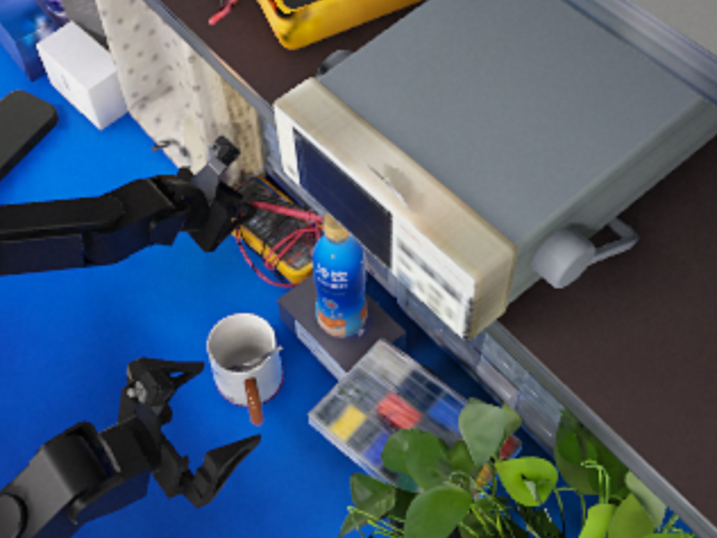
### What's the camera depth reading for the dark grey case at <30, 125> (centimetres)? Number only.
137.2

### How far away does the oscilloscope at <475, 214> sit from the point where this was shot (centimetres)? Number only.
63.5

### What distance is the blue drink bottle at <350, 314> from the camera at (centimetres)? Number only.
110.4

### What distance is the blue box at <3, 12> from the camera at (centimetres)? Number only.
141.1

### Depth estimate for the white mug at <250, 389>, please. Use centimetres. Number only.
107.2

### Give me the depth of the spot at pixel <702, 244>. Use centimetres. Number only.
72.7

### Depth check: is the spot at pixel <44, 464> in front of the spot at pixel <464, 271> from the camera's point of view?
nope

